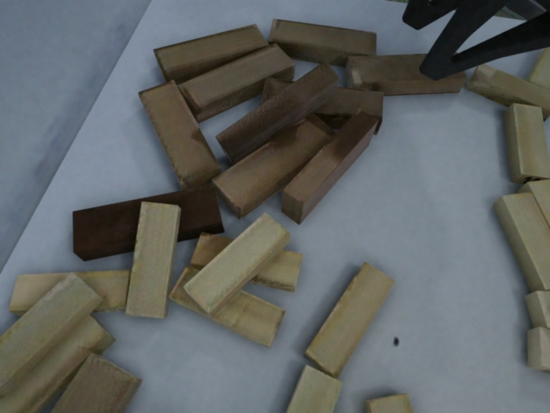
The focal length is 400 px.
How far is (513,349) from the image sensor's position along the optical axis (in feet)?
0.59

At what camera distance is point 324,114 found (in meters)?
0.23

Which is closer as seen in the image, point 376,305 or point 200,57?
point 376,305

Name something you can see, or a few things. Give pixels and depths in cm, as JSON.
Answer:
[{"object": "light block", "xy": [251, 317], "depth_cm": 17.4}]

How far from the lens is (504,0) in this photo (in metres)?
0.17

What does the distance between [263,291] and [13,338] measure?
0.10 metres

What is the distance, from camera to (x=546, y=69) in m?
0.25

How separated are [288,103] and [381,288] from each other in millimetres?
102

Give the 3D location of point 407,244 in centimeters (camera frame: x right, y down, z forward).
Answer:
(6.7, 2.0, 20.2)

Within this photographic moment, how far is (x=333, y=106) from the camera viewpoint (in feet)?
0.75

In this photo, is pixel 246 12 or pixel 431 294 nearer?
pixel 431 294

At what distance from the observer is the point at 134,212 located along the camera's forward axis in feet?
0.64

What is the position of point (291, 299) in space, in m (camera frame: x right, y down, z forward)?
(0.008, 0.044, 0.188)

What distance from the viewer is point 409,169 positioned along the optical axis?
8.81 inches

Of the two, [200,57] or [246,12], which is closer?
[200,57]

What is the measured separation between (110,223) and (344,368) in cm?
12.7

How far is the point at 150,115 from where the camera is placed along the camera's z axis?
223 mm

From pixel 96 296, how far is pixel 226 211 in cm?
7.3
